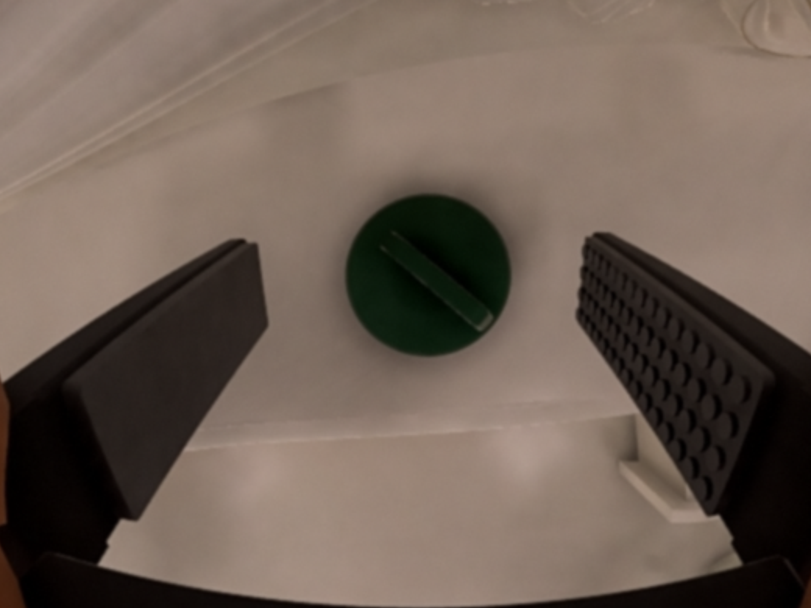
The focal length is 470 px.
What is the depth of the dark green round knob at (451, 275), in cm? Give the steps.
Actual size ≈ 5.4 cm
Endpoints: (344, 275), (511, 275)
Apparent size = 511 - 344 = 167 px
Depth = focal length * actual size / apparent size = 470 * 5.4 / 167 = 15.2 cm
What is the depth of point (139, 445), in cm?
5.2
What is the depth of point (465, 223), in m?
0.147
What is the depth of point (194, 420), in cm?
6.8
